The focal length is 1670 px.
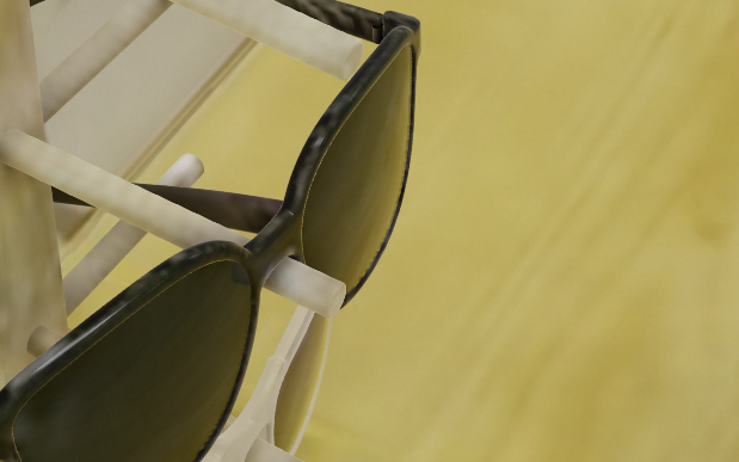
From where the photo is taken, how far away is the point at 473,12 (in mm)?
620

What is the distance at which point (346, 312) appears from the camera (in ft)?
1.672

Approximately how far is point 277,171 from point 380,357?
0.281 ft

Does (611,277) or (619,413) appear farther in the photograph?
(611,277)

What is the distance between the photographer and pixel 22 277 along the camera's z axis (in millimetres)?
379

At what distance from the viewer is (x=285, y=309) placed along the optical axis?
50.9 cm

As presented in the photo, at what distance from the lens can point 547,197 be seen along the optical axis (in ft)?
1.812

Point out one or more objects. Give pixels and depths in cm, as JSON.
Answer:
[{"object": "black sunglasses", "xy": [125, 392], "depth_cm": 30.2}]

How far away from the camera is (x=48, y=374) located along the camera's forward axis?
28.5 cm

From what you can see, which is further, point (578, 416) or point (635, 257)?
point (635, 257)

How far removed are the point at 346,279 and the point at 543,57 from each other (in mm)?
260

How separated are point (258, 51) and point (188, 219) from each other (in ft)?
0.869

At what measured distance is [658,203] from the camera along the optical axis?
0.554 metres

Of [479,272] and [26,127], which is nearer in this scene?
[26,127]

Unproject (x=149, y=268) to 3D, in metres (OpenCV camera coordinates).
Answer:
(-0.068, 0.011, 0.517)

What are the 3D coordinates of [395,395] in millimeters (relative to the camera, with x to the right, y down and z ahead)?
(8, 48, 488)

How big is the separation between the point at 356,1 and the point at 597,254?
0.484 feet

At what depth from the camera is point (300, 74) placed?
0.588m
